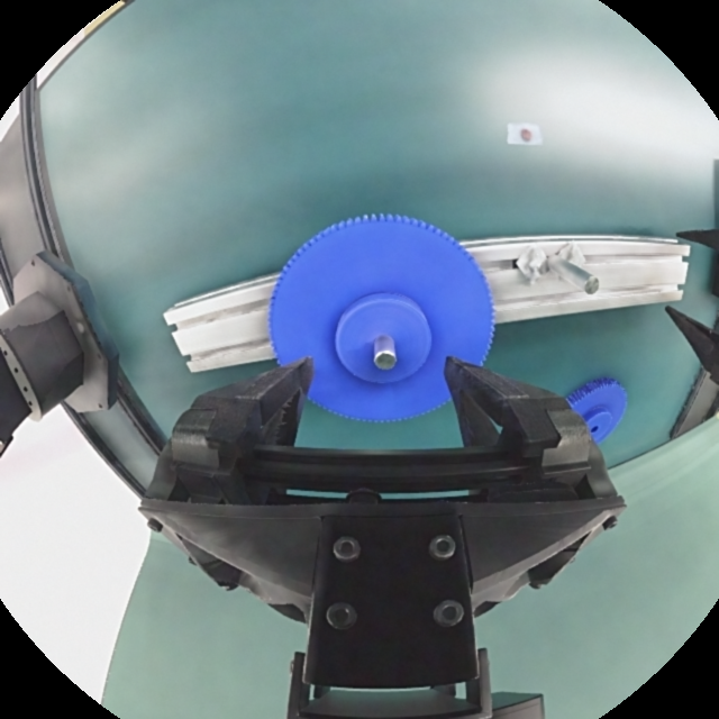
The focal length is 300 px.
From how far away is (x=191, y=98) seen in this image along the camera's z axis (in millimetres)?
140

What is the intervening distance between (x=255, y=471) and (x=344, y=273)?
124 mm

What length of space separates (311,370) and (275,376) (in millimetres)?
45

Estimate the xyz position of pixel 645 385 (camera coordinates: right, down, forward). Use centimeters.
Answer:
(39.1, 3.6, 27.2)

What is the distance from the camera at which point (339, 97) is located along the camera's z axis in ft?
0.488

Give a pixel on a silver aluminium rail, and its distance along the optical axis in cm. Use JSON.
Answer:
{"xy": [564, 272], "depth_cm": 15.5}

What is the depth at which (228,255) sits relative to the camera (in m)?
0.213

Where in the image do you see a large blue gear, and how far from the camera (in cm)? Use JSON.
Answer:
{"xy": [334, 279], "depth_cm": 17.2}

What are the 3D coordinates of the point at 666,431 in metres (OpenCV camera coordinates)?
(0.570, 0.134, 0.328)

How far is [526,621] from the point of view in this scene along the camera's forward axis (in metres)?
0.224

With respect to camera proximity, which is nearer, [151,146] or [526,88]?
[526,88]

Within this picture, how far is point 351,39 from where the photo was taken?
4.78 inches

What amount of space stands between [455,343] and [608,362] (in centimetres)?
22.7

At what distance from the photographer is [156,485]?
0.073 metres

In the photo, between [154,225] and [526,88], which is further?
[154,225]

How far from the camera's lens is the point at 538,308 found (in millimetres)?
197

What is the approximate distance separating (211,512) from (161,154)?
26.0cm

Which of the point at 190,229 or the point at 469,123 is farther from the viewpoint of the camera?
the point at 190,229

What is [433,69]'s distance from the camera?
133mm
